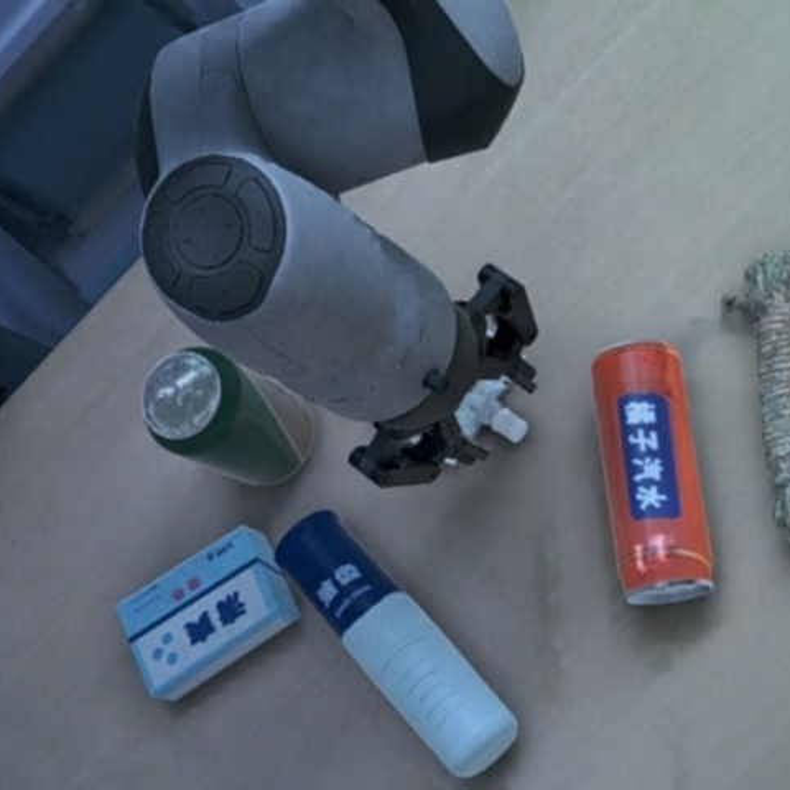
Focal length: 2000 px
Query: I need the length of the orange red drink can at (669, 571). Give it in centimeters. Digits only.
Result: 15.0
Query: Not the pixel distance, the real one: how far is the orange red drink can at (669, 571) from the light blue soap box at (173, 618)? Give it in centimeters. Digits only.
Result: 32.1
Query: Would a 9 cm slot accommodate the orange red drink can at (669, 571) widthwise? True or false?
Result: True.
